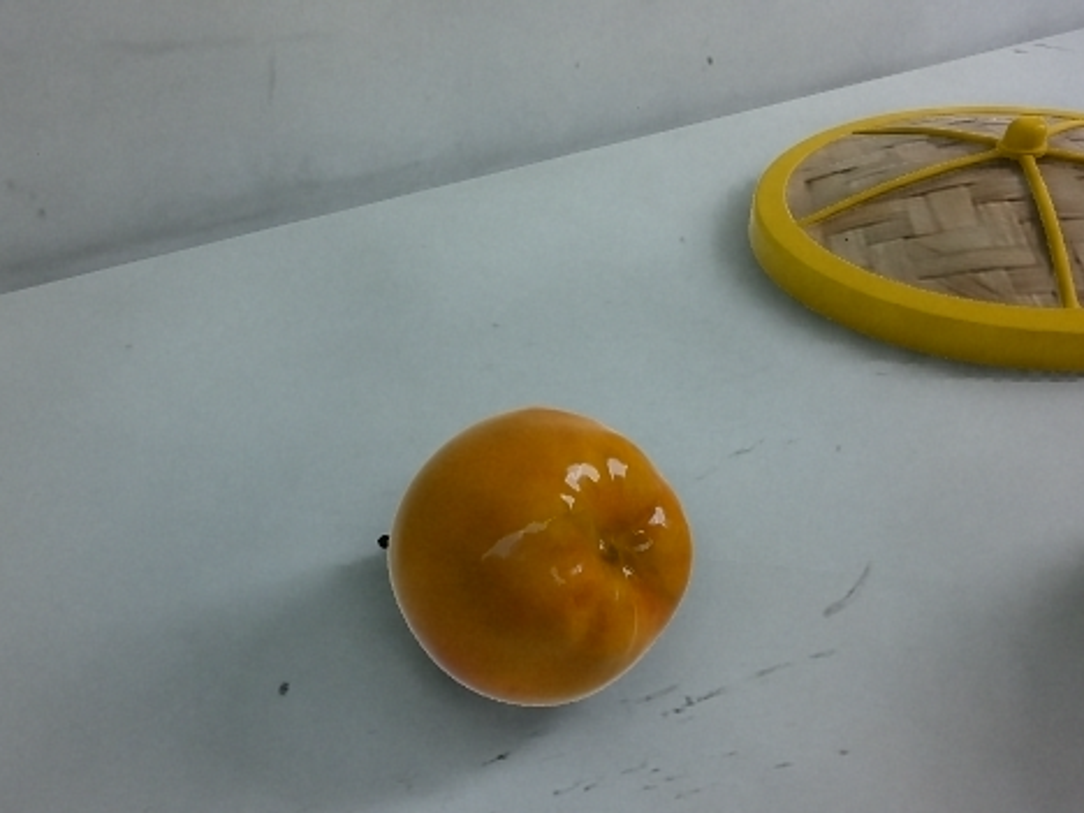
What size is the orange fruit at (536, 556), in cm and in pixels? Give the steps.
True size: about 7.5 cm
Edges: (433, 660), (641, 451)
Size in pixels = sqrt((641 - 433)^2 + (660 - 451)^2) = 295 px
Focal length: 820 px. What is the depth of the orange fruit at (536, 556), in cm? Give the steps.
Depth = focal length * true size / size in pixels = 820 * 7.5 / 295 = 20.8 cm
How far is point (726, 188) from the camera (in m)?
0.448
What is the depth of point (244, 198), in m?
0.477
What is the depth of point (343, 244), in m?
0.457
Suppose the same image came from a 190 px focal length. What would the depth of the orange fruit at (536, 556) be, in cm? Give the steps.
Depth = focal length * true size / size in pixels = 190 * 7.5 / 295 = 4.8 cm
